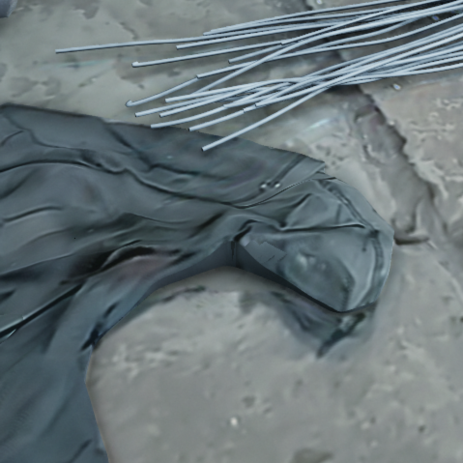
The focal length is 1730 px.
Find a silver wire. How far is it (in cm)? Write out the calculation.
Pixel: (249, 27)
Opposite edges: (203, 33), (398, 7)
Size in pixels = √((398 − 203)² + (33 − 7)²) = 197 px
True size ≈ 16.5 cm
Distance = focal length × true size ÷ size in pixels = 1730 × 16.5 ÷ 197 = 144.9 cm
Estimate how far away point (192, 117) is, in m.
1.32
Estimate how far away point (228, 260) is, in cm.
120.7
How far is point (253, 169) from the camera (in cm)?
129.0
